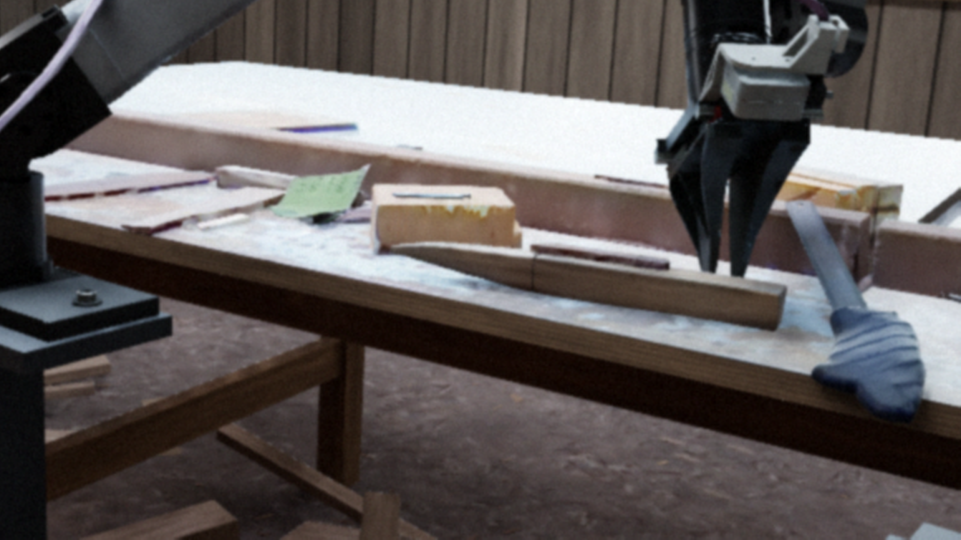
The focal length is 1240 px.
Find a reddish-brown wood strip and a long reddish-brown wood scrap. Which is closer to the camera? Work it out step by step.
Reddish-brown wood strip: at (637, 259), depth ≈ 79.8 cm
Long reddish-brown wood scrap: at (148, 186), depth ≈ 109.3 cm
Comparison: 79.8 < 109.3
Answer: reddish-brown wood strip
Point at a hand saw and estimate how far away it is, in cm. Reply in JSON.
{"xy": [870, 361], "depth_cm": 66.5}
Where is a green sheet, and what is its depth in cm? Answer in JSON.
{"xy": [312, 188], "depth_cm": 107.2}
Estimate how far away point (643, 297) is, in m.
0.791
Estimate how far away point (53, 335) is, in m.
0.634
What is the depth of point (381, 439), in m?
2.563
